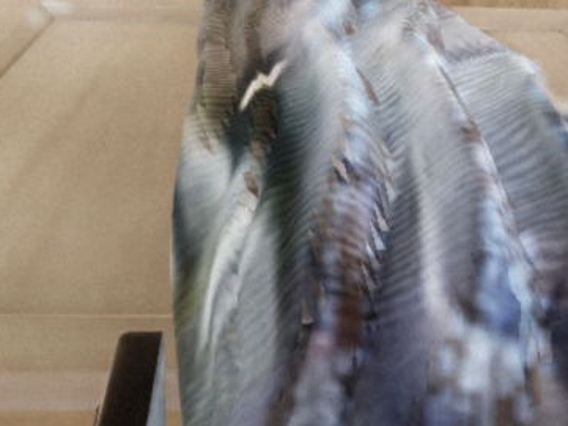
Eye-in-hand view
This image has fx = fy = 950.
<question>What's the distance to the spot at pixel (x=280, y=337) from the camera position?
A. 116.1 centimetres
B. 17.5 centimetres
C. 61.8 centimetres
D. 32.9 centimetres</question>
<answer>B</answer>
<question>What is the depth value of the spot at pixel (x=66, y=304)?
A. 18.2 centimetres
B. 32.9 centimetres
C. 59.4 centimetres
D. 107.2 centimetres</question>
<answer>B</answer>
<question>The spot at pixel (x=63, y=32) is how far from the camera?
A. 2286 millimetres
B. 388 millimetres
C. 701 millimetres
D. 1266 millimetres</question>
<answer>C</answer>
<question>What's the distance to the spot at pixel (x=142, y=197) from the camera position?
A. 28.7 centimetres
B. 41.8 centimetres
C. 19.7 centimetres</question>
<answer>B</answer>
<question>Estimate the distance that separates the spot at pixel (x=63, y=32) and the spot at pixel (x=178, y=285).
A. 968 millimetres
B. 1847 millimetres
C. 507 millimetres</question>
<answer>C</answer>
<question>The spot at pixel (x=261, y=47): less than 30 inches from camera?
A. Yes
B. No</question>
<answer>A</answer>
